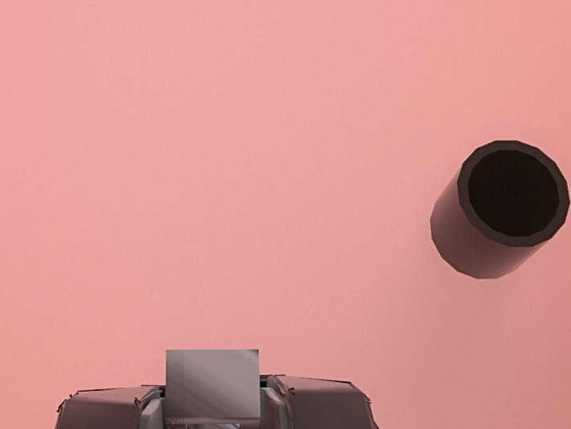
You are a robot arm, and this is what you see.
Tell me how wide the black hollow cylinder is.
14 mm

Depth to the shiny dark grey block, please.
113 mm

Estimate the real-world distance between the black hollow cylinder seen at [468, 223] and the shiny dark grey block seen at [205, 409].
46 mm

